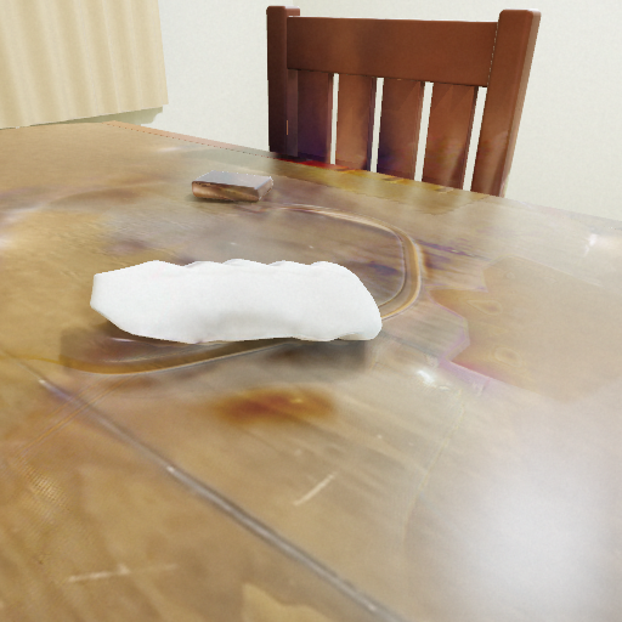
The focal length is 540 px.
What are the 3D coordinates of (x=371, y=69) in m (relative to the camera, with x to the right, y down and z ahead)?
(0.092, -0.368, 0.825)

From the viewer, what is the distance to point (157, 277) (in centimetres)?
39.5

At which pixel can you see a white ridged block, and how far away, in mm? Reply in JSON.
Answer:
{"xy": [252, 294], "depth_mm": 372}

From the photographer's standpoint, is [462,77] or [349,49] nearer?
[462,77]

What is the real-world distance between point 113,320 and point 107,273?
0.194 ft

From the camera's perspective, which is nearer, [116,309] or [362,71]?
[116,309]

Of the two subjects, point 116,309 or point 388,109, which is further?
point 388,109

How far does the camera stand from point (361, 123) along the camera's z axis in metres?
0.874

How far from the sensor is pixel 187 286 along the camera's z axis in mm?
379

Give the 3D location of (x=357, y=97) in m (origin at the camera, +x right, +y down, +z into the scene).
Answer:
(0.075, -0.340, 0.861)

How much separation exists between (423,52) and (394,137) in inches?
5.05

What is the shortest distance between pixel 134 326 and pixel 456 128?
1.978ft

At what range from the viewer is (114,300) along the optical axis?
38.0 cm

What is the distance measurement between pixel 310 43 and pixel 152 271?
0.624 meters

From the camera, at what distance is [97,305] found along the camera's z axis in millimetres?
383

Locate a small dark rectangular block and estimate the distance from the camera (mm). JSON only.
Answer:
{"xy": [243, 186], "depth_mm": 703}

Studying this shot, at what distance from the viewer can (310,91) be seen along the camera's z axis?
2.983 feet

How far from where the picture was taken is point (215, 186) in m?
0.707

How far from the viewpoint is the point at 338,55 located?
2.784 ft
